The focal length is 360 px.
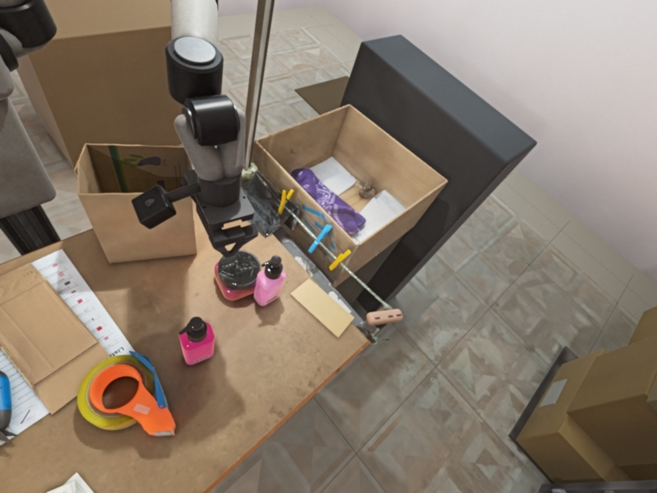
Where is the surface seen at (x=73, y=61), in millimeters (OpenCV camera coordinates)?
(-1071, -777, 1522)

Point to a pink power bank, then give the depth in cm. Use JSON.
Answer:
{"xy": [397, 317], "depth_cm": 84.0}

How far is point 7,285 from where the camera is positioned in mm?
697

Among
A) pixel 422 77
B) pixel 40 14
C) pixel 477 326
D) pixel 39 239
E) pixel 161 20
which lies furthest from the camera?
pixel 477 326

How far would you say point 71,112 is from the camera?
1.669 m

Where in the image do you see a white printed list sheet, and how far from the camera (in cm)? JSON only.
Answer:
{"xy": [53, 270], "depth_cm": 73.8}

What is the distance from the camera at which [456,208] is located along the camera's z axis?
1238 millimetres

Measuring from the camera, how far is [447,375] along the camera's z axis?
1.860m

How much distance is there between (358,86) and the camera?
1.313 metres

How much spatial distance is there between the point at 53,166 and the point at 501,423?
266.5cm

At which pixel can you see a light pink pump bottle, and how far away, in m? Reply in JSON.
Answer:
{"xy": [267, 291], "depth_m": 0.755}

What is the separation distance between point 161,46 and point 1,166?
1315mm

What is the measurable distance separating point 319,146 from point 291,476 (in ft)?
4.203

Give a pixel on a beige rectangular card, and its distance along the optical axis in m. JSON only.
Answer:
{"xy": [306, 294], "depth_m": 0.859}

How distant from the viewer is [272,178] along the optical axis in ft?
3.383

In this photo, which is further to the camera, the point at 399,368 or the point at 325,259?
the point at 399,368

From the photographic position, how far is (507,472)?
167.0 centimetres

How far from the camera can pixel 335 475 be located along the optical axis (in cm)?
148.1

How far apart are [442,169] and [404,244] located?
0.389m

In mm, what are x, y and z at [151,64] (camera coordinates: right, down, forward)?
(-857, -877, 1751)

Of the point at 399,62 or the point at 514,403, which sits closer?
the point at 399,62
